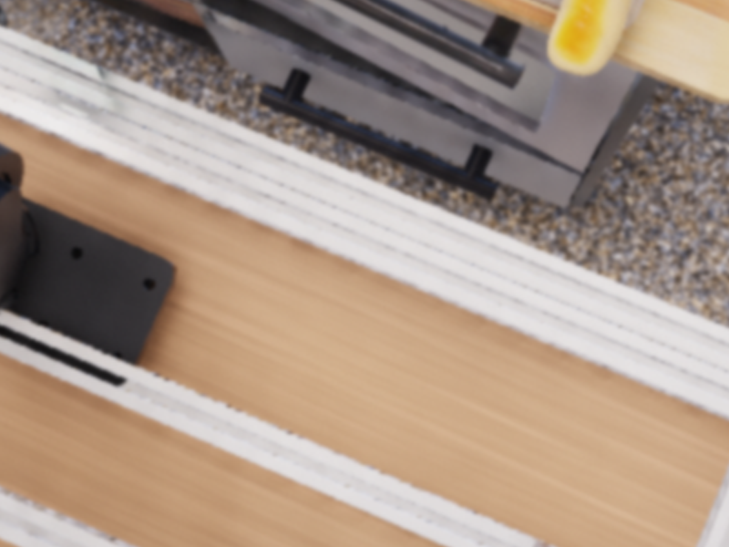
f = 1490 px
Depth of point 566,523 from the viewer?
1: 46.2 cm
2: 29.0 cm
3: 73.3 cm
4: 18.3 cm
3
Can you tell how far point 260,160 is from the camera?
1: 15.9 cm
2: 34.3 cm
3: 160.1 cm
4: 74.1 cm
4
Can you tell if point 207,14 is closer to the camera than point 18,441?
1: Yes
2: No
2
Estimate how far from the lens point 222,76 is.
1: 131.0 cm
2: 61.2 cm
1
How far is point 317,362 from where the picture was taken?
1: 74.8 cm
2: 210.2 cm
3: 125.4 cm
1
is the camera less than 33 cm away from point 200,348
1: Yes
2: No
2
